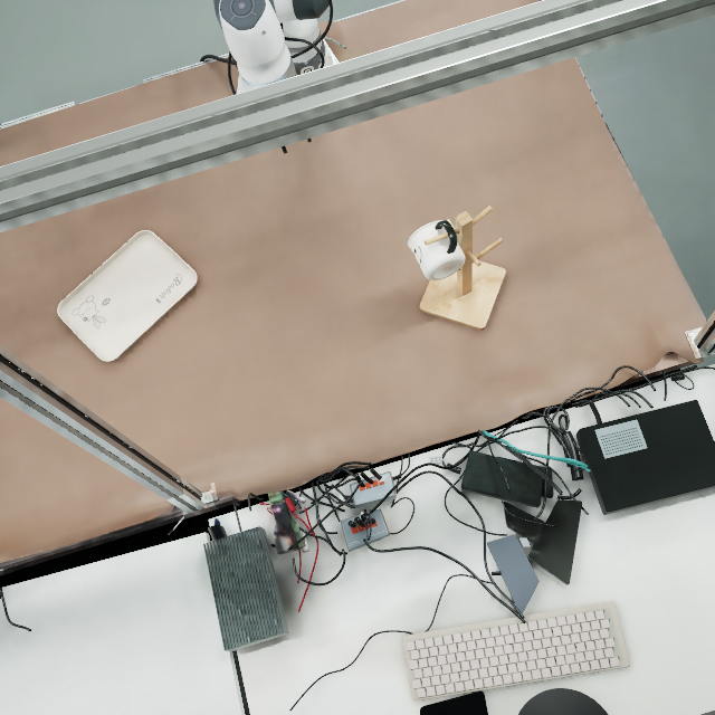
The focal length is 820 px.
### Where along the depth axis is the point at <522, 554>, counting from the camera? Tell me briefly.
About 5.5 feet.

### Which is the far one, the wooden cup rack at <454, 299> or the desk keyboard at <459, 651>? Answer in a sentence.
The wooden cup rack sits farther back.

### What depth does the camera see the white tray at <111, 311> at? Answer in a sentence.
The camera is 6.6 feet from the white tray at <111, 311>.

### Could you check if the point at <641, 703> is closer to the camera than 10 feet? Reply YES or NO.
YES.

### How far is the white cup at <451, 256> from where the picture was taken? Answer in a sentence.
I'd estimate 5.3 feet.

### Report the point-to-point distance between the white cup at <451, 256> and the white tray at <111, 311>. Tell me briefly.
Estimated: 2.9 feet.

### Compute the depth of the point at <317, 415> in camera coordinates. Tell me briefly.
6.0 feet.

